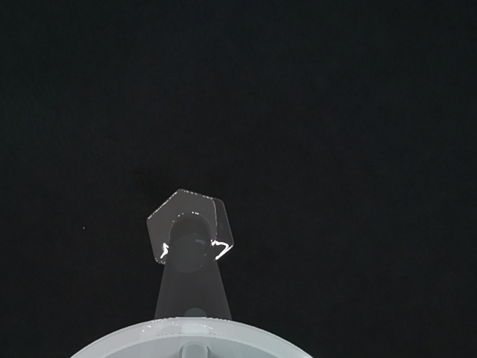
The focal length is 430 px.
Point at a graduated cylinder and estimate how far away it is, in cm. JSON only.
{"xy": [194, 236], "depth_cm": 22.5}
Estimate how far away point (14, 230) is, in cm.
30.9
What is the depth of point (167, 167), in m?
0.302
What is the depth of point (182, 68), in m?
0.293
